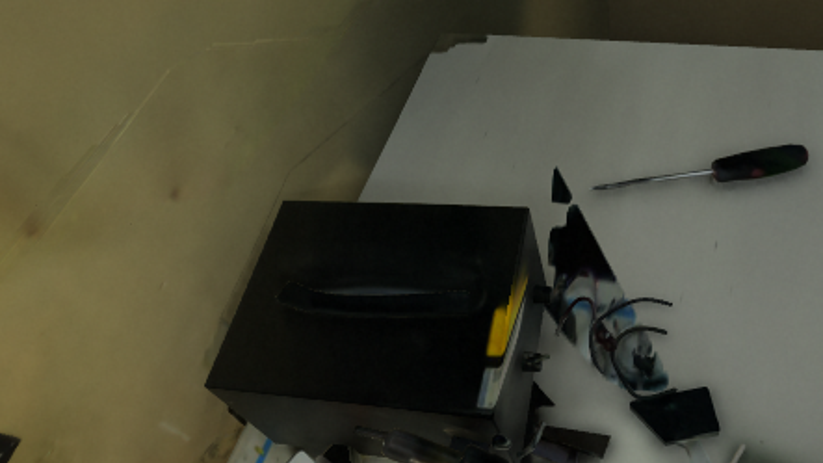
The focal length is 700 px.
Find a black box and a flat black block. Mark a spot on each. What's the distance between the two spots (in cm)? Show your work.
Black box: at (428, 294), depth ≈ 57.5 cm
Flat black block: at (669, 411), depth ≈ 62.5 cm
Offset in the image plane ≈ 23.7 cm
Depth offset = 62.5 - 57.5 = 5.0 cm
Distance = √(offset in the image plane² + depth offset²) = √(23.7² + 5.0²) = 24.2 cm
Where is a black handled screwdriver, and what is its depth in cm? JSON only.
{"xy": [771, 162], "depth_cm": 74.1}
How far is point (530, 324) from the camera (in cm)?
64.7
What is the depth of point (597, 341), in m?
0.673
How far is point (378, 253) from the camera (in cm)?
62.0
